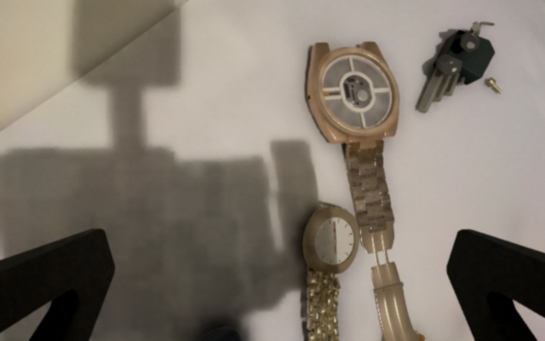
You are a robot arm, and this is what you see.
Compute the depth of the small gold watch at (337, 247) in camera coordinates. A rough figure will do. Roughly 15 centimeters from the viewpoint.
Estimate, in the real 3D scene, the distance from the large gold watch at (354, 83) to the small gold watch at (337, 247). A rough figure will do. About 9 centimeters.
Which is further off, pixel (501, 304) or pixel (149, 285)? Pixel (149, 285) lies farther out.
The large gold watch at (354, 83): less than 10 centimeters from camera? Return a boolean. False
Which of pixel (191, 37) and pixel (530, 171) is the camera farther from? Pixel (530, 171) is further.
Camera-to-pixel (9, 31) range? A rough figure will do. Pixel (9, 31) sits about 15 centimeters away.
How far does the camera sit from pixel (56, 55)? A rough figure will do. It's roughly 15 centimeters from the lens.
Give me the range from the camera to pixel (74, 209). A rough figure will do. Somewhere near 14 centimeters.
